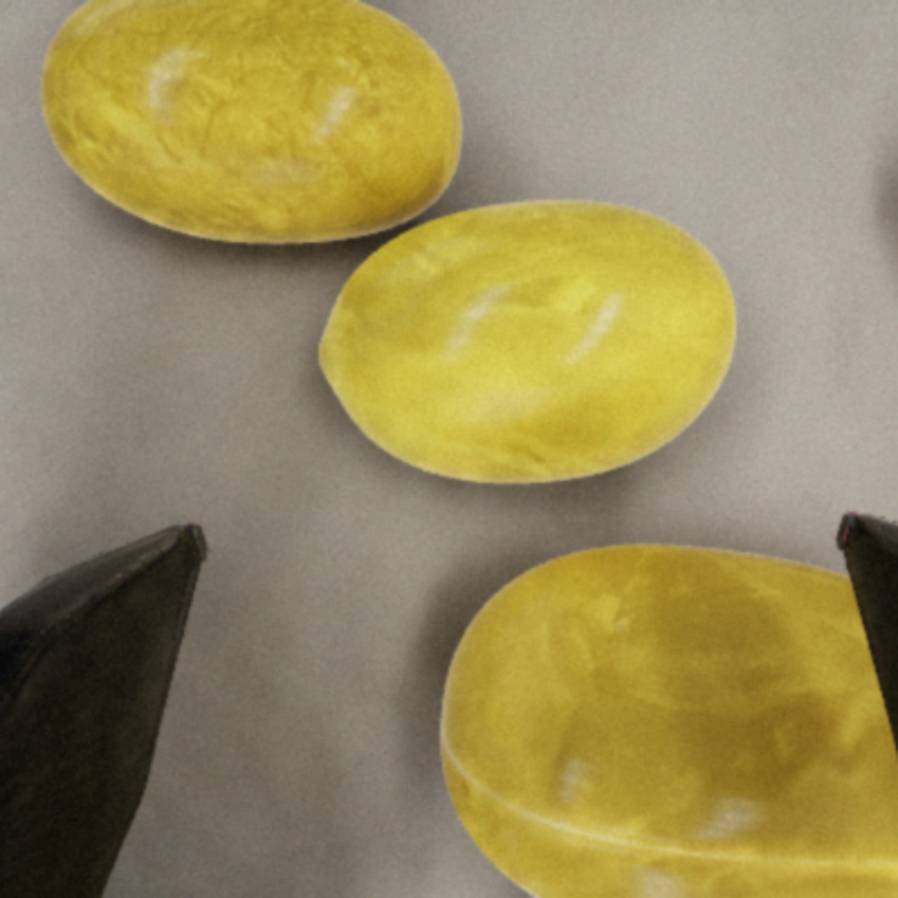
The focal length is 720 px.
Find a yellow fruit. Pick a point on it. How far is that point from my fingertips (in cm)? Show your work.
Where the fingertips would meet: at (507, 532), depth ≈ 9.6 cm
Yellow fruit: at (239, 115), depth ≈ 12.2 cm
Forward = object depth − fingertip depth = 12.2 − 9.6 = 2.6 cm
Right of the fingertips ≈ -4.5 cm
Down from the fingertips ≈ -6.7 cm
Distance = √(forward² + right² + down²) = √(2.6² + (-4.5)² + (-6.7)²) = 8.5 cm
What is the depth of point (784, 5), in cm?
18.3
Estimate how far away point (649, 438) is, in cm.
12.7
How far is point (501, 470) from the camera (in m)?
0.127
